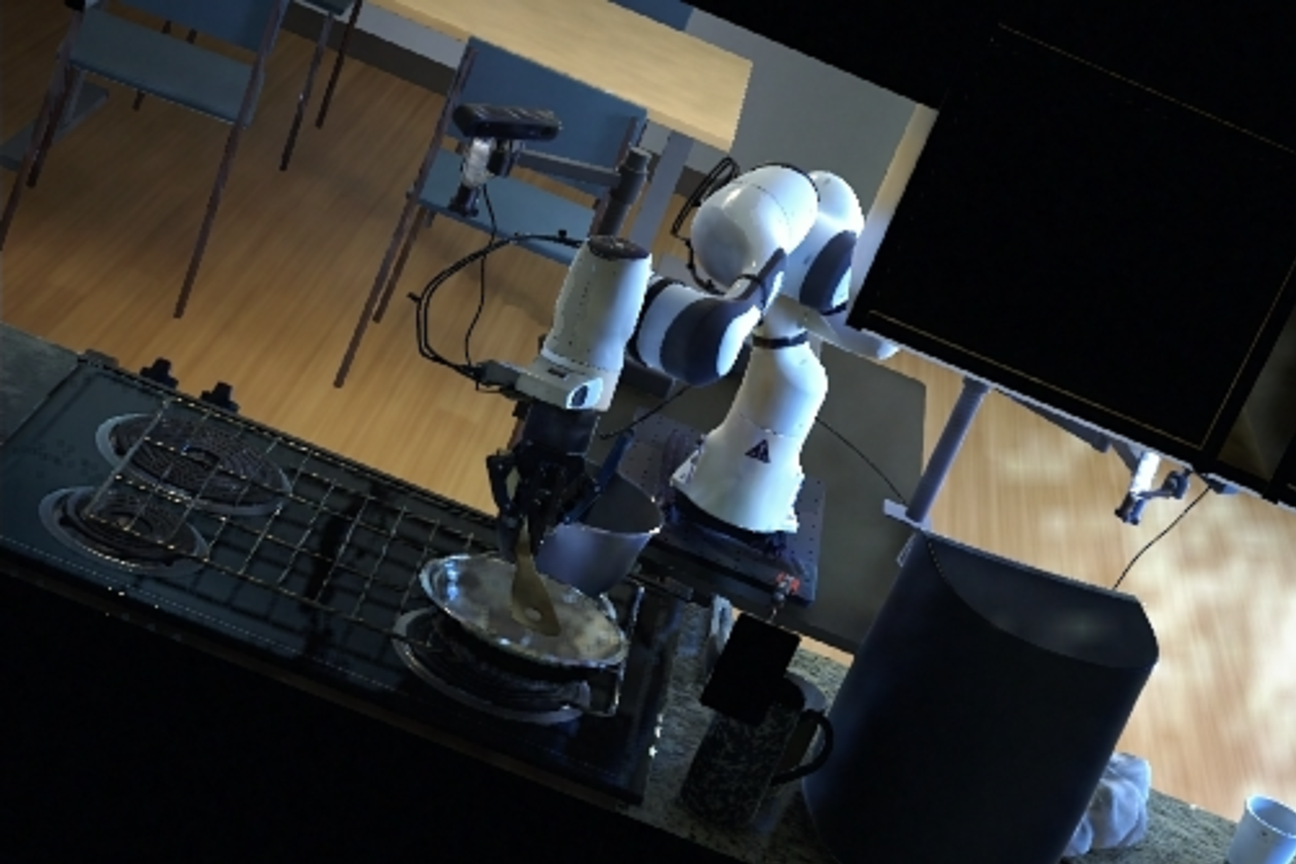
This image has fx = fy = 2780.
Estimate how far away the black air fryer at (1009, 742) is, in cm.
304.4
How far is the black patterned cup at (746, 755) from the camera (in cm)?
299.5
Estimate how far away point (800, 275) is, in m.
3.371
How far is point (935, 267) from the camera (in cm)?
271.2
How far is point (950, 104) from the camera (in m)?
2.646
